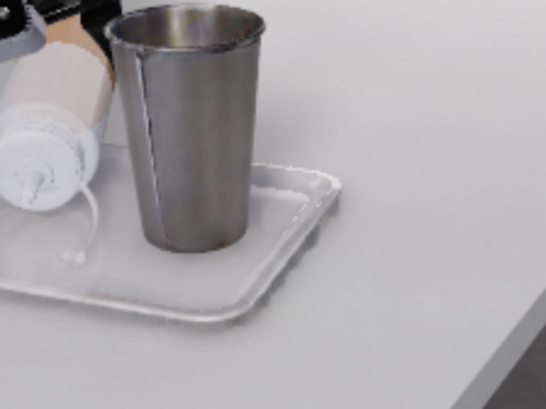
[request] What's the distance to the spot at pixel (435,381) from the camera position? Answer in mm.
[reply] 551 mm
[request] The spot at pixel (196,398) and the spot at pixel (305,76): which is further from the camera?
[reply] the spot at pixel (305,76)
[request] Is the steel cup at (198,161) less than 940 mm from the camera?
[reply] yes
